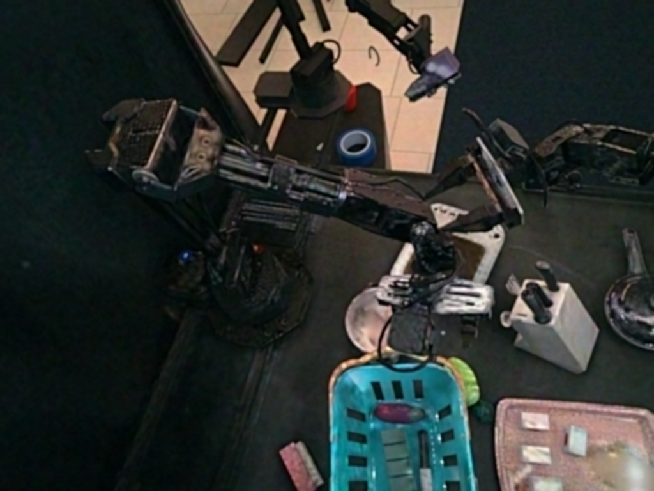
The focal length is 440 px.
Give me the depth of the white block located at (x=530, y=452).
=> The depth is 61.3 centimetres.
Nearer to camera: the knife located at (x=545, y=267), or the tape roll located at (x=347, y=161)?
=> That's the knife.
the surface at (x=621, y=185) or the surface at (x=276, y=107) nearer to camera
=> The surface at (x=276, y=107) is in front.
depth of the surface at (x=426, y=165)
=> It's about 184.3 centimetres away.
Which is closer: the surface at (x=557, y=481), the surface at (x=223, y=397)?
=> It looks like the surface at (x=557, y=481) is nearer.
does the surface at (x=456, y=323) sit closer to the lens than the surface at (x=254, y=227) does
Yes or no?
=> yes
